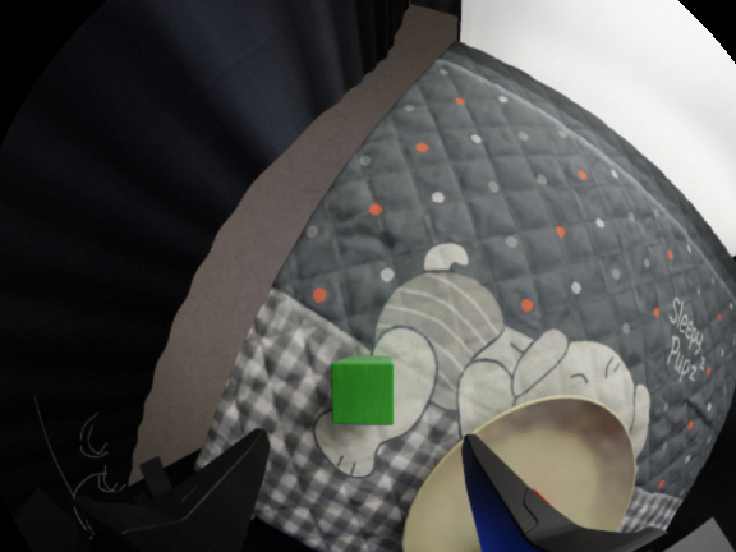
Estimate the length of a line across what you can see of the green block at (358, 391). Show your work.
Physical span ≈ 2.8 cm
Edges: (330, 391), (393, 391)
Span in the image = 393 − 330 = 63 px
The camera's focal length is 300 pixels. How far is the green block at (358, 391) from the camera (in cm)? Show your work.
Depth = focal length × physical span ÷ span in the image = 300 × 2.8 ÷ 63 = 13.3 cm
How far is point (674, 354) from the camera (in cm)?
19.3
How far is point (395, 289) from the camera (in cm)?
19.6
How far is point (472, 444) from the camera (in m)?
0.097
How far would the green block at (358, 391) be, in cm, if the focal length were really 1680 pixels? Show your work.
Depth = focal length × physical span ÷ span in the image = 1680 × 2.8 ÷ 63 = 74.7 cm
